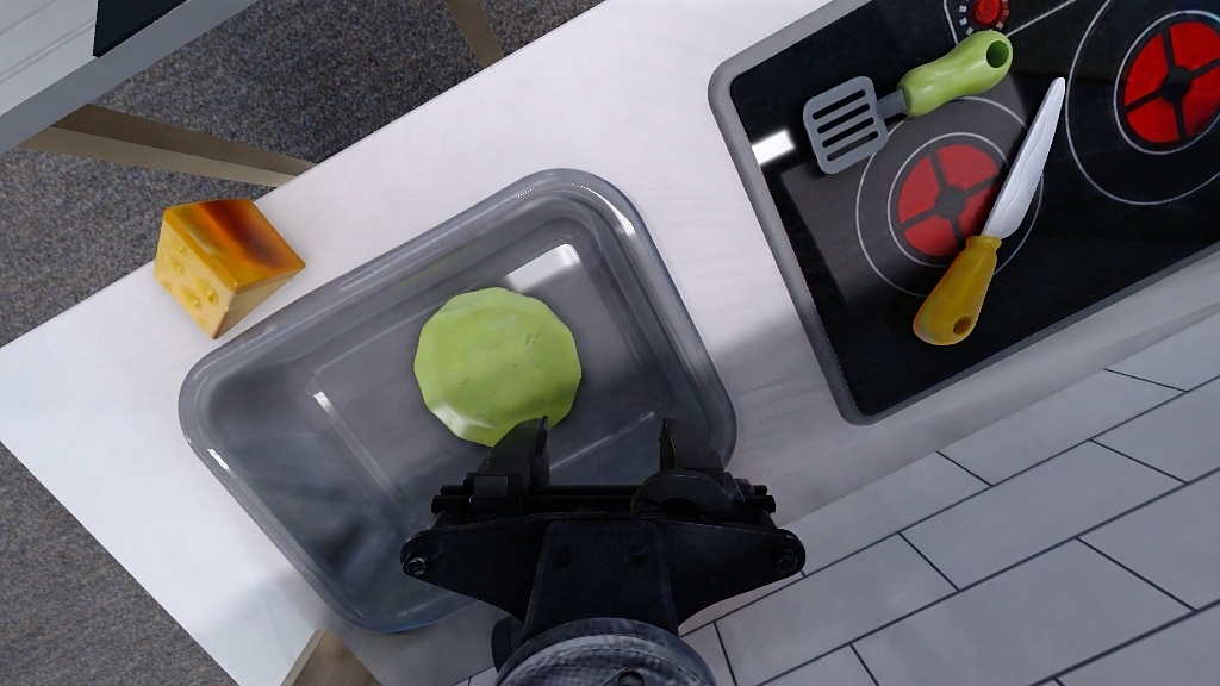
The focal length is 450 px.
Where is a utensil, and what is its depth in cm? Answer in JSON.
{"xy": [968, 280], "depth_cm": 20.8}
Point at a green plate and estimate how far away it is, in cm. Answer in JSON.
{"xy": [466, 360], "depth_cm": 27.9}
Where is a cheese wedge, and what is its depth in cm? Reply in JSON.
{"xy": [232, 262], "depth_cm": 17.6}
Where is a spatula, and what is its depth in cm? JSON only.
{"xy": [985, 67], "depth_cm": 18.5}
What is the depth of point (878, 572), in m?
0.207
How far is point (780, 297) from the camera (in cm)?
22.6
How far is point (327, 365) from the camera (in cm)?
27.7
